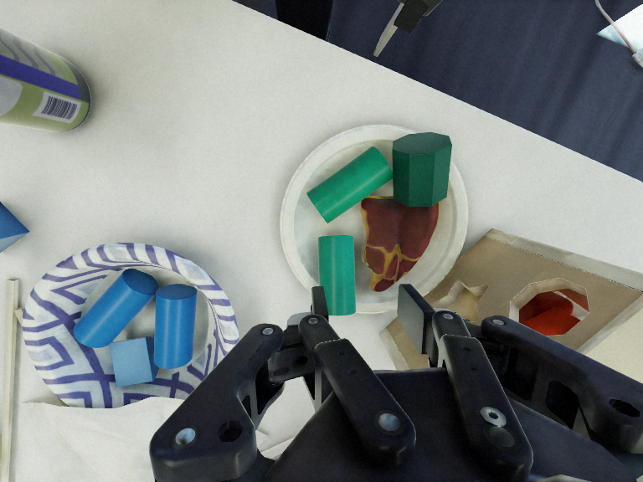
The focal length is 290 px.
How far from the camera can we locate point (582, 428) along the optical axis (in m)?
0.082

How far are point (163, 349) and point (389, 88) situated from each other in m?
0.265

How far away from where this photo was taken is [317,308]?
137 mm

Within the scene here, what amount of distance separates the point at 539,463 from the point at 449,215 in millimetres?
196

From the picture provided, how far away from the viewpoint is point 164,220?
23.1cm

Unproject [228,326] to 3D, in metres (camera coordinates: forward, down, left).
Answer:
(0.218, 0.064, 0.070)

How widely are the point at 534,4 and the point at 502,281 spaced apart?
45.65 inches

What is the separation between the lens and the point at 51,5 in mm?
192

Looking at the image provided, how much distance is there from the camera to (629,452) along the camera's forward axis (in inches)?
2.88

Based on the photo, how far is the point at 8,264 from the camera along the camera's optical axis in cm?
22.9

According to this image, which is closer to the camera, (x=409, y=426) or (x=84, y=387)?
(x=409, y=426)

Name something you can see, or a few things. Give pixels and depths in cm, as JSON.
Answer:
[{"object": "green cylinder", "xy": [336, 254], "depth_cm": 21.8}, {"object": "blue block", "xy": [126, 359], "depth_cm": 23.6}, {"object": "wooden chopsticks", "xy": [11, 364], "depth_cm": 24.3}, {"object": "dark green block", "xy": [427, 155], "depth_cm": 18.4}, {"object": "toy steak", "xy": [407, 242], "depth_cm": 23.9}, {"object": "blue cylinder", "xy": [167, 353], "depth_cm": 22.4}]

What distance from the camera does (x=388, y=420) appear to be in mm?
66

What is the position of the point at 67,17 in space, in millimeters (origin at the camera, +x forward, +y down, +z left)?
(194, -150, 170)

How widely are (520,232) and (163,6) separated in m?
0.330

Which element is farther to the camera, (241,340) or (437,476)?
(241,340)

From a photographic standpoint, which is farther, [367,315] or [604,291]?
[367,315]

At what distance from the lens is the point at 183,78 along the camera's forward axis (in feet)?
0.684
